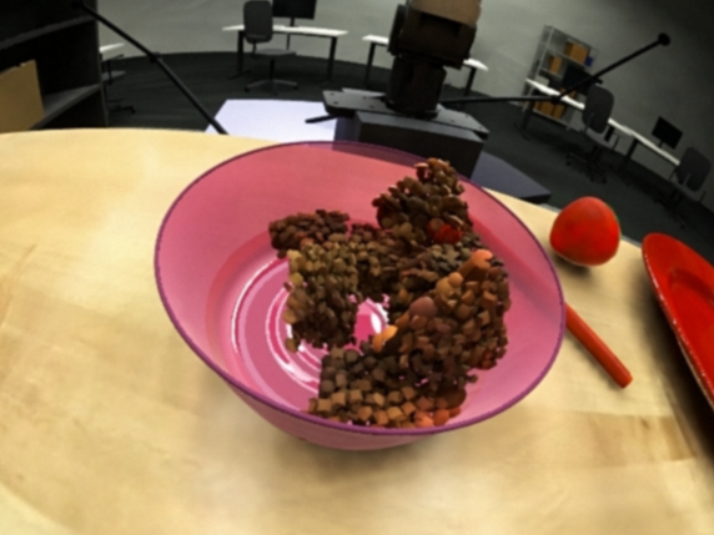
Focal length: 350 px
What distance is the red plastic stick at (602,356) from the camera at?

5.2 in

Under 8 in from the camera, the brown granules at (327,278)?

yes

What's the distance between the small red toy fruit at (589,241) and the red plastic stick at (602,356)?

2.8 in

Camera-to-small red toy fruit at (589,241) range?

6.7 in

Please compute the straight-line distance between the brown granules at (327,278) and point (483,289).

1.7 in

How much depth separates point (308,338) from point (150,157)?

3.8 in

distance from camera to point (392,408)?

3.4 in

